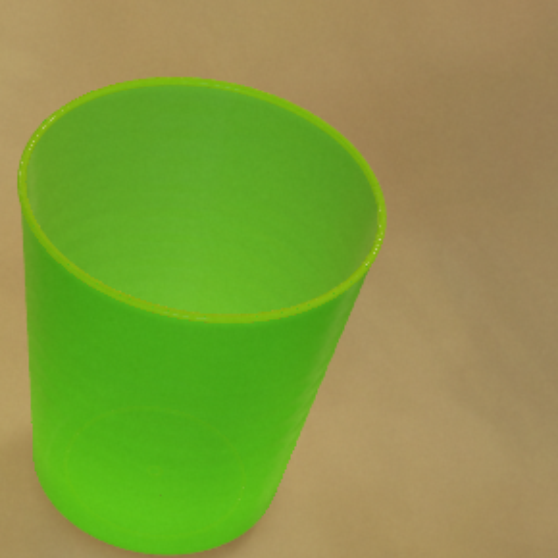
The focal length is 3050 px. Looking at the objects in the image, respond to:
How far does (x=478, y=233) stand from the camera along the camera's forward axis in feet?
2.45

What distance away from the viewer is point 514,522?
675 millimetres

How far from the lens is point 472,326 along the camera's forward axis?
72.1cm

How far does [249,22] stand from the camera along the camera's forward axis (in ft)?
2.62

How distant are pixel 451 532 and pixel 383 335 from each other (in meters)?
0.06

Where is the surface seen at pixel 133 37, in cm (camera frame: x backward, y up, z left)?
(-78.5, 6.2, 3.7)

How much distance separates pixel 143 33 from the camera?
0.79 m

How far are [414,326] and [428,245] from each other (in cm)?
3.0

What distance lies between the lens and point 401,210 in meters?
0.75

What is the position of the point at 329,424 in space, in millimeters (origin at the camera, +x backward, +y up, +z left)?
(-689, -33, -12)

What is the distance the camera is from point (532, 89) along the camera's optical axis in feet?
2.60

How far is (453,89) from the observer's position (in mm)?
789
